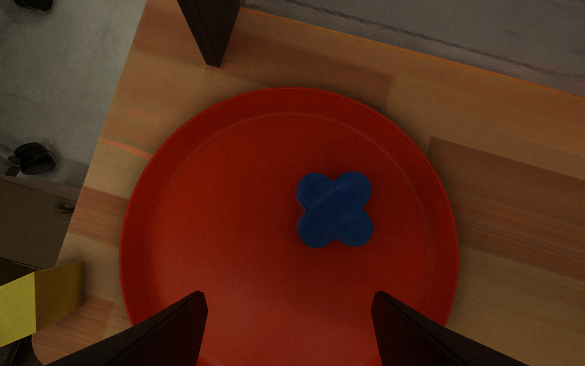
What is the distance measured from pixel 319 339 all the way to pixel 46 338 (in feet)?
0.522

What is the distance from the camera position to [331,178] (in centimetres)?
20.9

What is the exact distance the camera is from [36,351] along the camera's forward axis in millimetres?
205

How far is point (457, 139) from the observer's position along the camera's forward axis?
21.5 cm

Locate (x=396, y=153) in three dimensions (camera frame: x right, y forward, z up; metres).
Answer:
(0.061, 0.207, 0.017)

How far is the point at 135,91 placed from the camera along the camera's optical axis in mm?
219

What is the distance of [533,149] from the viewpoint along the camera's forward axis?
21.5cm

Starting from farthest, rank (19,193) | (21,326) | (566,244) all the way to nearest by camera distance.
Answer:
(19,193), (566,244), (21,326)

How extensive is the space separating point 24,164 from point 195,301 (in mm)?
815

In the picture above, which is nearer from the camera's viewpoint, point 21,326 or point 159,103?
point 21,326

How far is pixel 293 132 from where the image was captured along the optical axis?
21.1 centimetres

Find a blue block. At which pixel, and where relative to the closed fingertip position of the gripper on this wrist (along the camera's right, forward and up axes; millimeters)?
(320, 223), offset (14, 47, 21)

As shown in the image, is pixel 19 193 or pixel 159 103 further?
pixel 19 193

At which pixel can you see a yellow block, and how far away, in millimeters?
[20,311], 168 millimeters

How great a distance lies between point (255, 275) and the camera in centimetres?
20.4

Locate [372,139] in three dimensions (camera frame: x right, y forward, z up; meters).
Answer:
(0.047, 0.210, 0.026)

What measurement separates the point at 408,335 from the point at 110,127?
0.205 m

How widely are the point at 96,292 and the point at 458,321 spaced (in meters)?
0.214

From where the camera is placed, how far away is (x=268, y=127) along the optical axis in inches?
8.33
